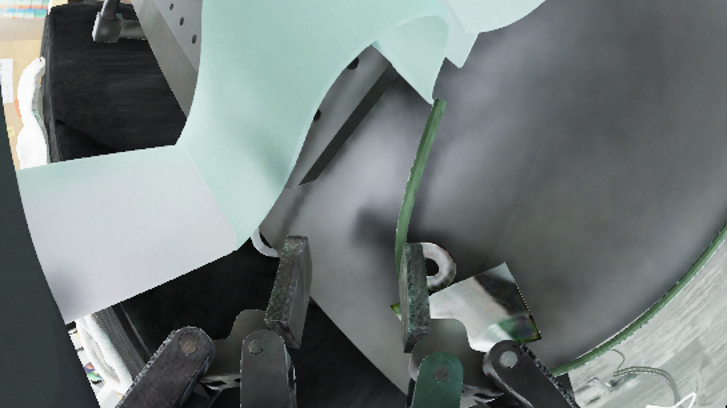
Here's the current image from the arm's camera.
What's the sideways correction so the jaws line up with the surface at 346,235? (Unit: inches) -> The horizontal offset in the image from the tool tip to the surface at 346,235 is 0.2 inches left.
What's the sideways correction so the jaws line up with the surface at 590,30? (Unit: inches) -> The horizontal offset in the image from the tool tip to the surface at 590,30 is 3.2 inches right.
